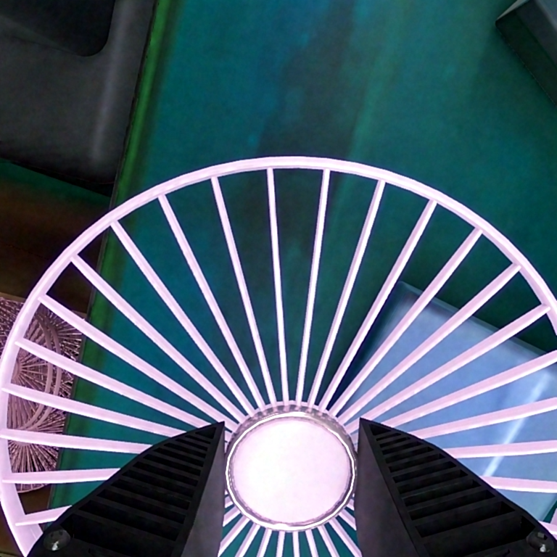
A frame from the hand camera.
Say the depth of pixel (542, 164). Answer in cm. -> Close to 19.7 centimeters.
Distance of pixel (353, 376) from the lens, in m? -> Approximately 0.198 meters.
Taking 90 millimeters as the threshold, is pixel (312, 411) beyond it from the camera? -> Yep
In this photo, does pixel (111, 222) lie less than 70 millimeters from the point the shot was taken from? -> Nope
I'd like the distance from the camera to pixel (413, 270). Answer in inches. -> Its depth is about 8.1 inches.
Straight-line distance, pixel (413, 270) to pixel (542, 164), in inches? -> That's roughly 2.3 inches.
